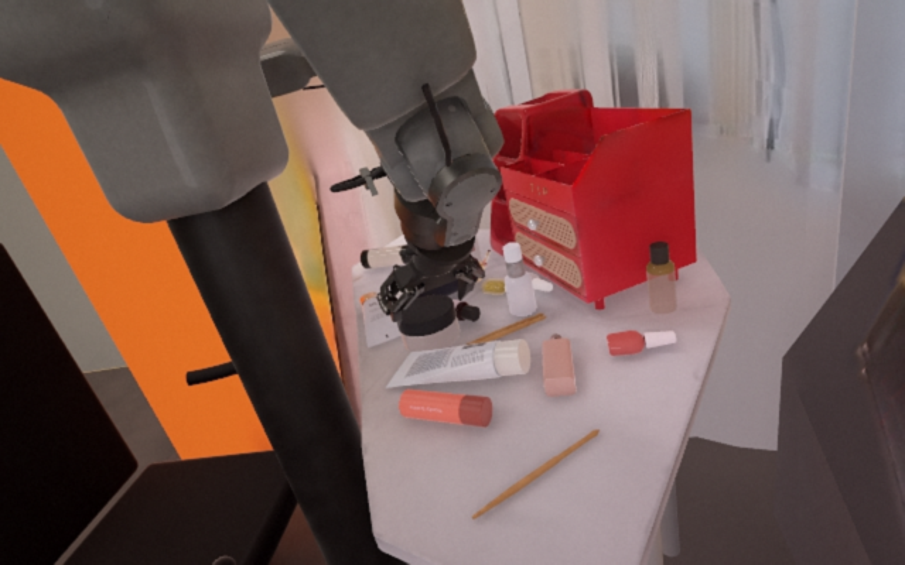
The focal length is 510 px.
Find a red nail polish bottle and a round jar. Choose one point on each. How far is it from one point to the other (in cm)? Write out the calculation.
Red nail polish bottle: pixel (632, 339), depth: about 57.8 cm
Round jar: pixel (447, 338), depth: about 68.9 cm
Offset in the image plane: about 21.1 cm
Depth offset = 68.9 - 57.8 = 11.1 cm
Straight-line distance = sqrt(offset in the image plane^2 + depth offset^2) = sqrt(21.1^2 + 11.1^2) = 23.8 cm
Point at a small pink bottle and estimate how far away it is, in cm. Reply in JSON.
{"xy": [562, 377], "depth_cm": 53.9}
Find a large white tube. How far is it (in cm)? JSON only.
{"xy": [471, 367], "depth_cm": 59.0}
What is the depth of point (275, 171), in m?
0.661
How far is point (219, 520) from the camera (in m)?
0.921
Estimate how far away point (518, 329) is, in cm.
69.3
